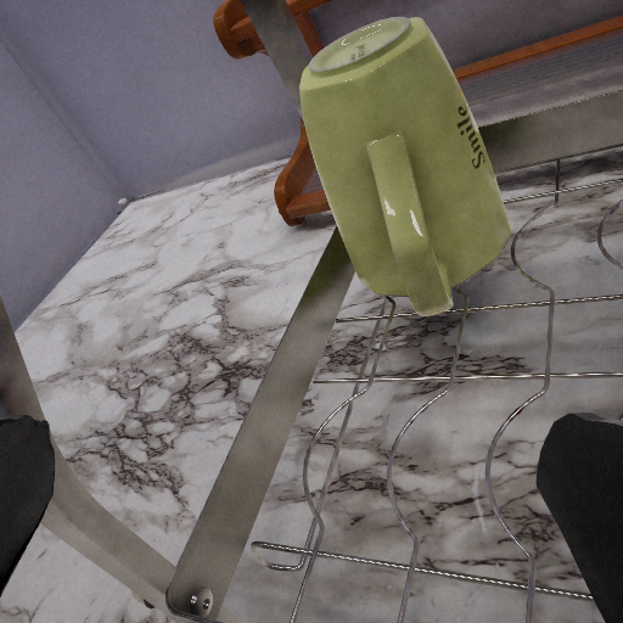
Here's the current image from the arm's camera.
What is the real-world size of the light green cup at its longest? approximately 13.1 centimeters
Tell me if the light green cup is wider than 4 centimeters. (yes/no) yes
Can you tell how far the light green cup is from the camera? approximately 23.7 centimeters
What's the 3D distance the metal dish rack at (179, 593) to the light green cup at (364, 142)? approximately 18.5 centimeters
